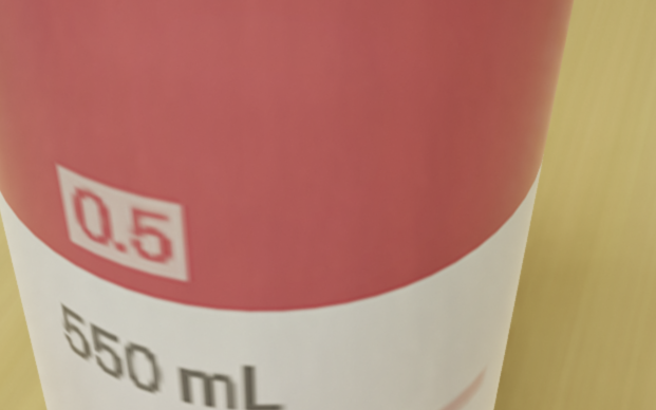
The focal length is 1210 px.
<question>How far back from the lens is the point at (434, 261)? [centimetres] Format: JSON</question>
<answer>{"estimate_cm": 11.4}</answer>
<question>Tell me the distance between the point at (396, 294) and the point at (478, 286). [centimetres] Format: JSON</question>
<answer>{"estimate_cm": 1.2}</answer>
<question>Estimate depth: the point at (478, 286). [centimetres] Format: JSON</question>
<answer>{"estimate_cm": 12.3}</answer>
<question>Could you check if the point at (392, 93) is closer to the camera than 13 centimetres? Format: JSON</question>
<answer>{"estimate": true}</answer>
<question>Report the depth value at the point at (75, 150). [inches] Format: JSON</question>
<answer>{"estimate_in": 4.0}</answer>
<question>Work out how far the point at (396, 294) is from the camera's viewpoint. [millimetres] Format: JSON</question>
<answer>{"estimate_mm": 114}</answer>
